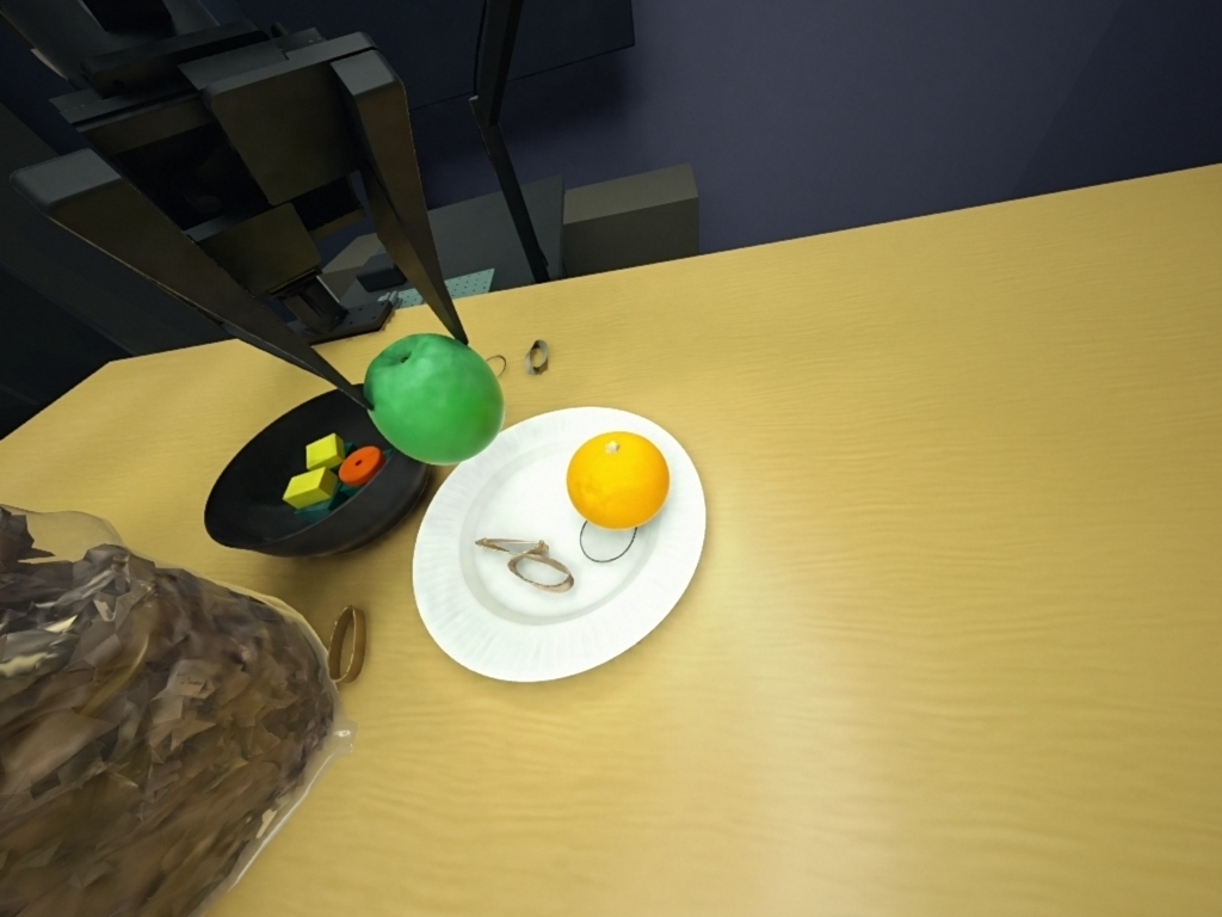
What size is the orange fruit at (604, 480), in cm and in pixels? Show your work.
Real span ≈ 7.3 cm
Edges: (565, 480), (670, 480)
Apparent span = 670 - 565 = 105 px
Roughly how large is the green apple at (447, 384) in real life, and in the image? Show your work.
Real span ≈ 7.5 cm
Edges: (390, 442), (479, 354)
Apparent span = sqrt((479 - 390)^2 + (442 - 354)^2) = 125 px
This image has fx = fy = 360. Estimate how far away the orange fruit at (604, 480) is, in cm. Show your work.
Distance from the camera = focal length * real span / apparent span = 360 * 7.3 / 105 = 25.0 cm
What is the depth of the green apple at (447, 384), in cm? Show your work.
Distance from the camera = focal length * real span / apparent span = 360 * 7.5 / 125 = 21.6 cm
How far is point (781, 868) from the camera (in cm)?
16.4
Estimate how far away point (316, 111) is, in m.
0.135
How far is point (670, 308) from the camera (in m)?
0.451
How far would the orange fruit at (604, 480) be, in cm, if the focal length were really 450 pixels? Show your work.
Distance from the camera = focal length * real span / apparent span = 450 * 7.3 / 105 = 31.3 cm
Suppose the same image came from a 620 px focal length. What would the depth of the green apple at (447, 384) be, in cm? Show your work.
Distance from the camera = focal length * real span / apparent span = 620 * 7.5 / 125 = 37.2 cm
